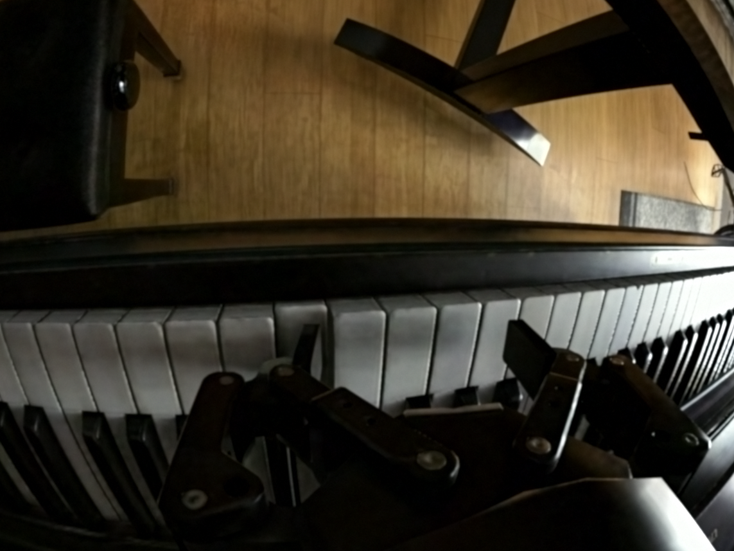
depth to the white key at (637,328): 8.2 in
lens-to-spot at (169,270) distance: 5.5 in
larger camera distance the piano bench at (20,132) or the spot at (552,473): The piano bench at (20,132)
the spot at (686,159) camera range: 48.3 in
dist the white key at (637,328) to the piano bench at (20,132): 26.0 in
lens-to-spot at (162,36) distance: 25.7 in
